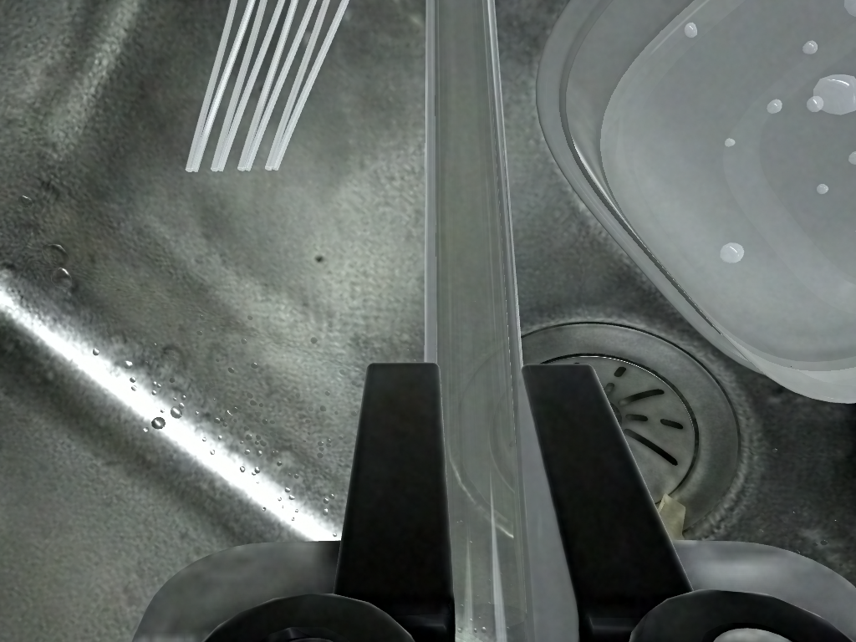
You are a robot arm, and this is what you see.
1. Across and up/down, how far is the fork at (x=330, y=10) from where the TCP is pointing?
21 mm to the left; 43 mm up
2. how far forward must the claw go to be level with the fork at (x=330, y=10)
Approx. 73 mm
